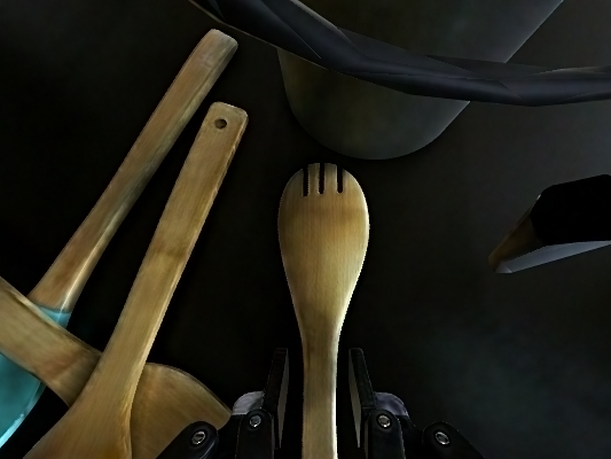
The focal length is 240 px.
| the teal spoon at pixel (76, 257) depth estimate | 152 mm |
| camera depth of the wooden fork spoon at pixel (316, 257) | 146 mm |
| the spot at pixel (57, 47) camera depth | 197 mm |
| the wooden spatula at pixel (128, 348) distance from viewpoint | 135 mm |
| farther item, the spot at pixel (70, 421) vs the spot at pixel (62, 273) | The spot at pixel (62, 273) |
